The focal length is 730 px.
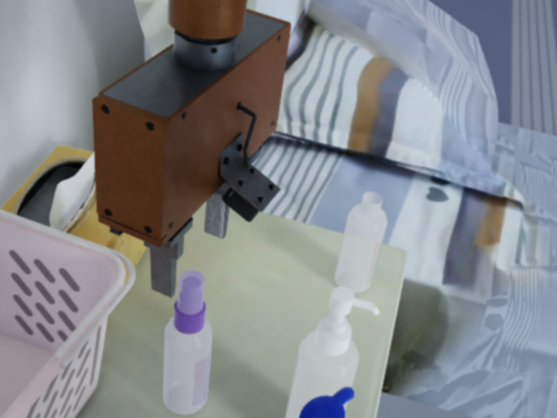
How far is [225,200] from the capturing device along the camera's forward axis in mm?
468

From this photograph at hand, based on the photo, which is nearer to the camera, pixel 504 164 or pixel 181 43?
pixel 181 43

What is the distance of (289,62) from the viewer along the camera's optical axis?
125.2 cm

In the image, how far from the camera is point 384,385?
3.382 ft

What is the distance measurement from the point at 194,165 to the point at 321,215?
0.622m

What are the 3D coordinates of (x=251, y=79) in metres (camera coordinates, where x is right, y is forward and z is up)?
(-0.017, 0.452, 0.080)

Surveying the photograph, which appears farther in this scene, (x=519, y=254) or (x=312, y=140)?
(x=312, y=140)

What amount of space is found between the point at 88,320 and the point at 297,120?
2.264 feet

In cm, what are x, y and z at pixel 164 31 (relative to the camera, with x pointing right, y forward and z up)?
(-11.1, 71.9, 17.3)

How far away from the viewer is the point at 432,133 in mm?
1126

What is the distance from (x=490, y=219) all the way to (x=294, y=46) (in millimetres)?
471

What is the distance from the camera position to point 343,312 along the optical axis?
1.663ft

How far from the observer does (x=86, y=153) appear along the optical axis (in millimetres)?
760

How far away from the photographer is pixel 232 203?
18.40 inches

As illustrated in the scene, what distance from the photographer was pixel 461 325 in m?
0.932

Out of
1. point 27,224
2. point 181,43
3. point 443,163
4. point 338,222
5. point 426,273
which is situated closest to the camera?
point 181,43

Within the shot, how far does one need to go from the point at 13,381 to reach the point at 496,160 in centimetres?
84.7
